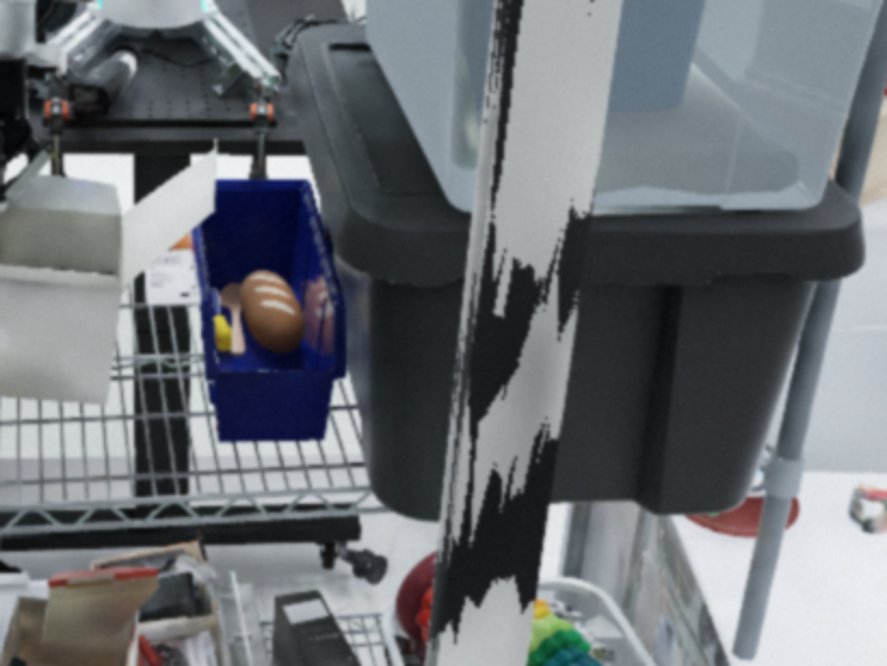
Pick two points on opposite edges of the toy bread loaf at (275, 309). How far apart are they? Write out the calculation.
True span ≈ 5.6 cm
Opposite edges: (247, 324), (295, 299)
Span in pixels = √((295 − 247)² + (324 − 299)²) = 54 px
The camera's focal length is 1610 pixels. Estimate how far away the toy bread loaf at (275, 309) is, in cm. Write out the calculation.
Distance = focal length × true span ÷ span in pixels = 1610 × 5.6 ÷ 54 = 167.0 cm
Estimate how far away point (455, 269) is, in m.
1.25
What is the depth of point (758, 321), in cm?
134.1
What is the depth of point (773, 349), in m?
1.36
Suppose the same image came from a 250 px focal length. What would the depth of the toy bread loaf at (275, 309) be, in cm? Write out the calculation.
Distance = focal length × true span ÷ span in pixels = 250 × 5.6 ÷ 54 = 25.9 cm
